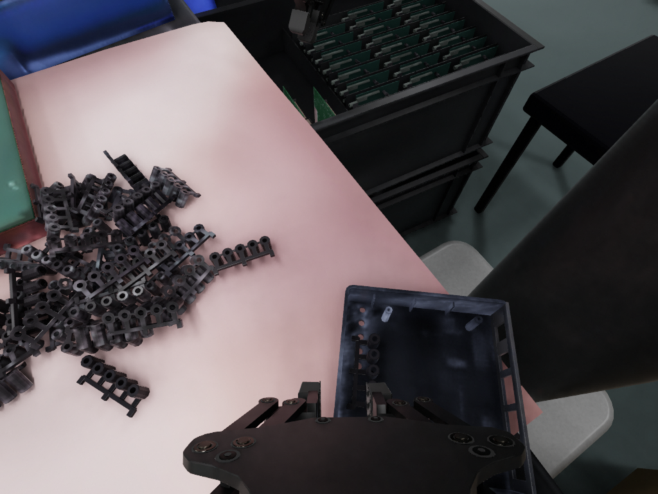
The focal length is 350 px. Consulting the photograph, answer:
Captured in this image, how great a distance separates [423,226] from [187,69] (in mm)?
887

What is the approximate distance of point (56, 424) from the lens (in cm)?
22.4

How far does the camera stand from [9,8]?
360 mm

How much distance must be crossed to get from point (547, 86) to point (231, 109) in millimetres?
800

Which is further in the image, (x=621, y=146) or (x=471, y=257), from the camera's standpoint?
(x=471, y=257)

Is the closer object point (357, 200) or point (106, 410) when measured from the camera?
point (106, 410)

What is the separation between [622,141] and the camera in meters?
0.177

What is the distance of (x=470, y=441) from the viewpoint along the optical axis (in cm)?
9.3

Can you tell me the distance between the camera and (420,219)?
3.652 feet

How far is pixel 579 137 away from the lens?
75.5 centimetres

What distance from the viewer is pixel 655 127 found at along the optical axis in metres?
0.152

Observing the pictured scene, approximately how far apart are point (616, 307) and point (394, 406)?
0.459ft

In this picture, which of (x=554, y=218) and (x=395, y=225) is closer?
(x=554, y=218)

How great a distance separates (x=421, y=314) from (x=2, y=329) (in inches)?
12.01

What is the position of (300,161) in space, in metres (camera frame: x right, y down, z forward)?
(-0.027, -0.081, 0.331)

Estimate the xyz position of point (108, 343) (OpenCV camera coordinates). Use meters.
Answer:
(-0.150, 0.066, 0.236)

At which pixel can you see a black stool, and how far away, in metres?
(615, 97), 0.796 metres

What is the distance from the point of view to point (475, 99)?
2.430ft
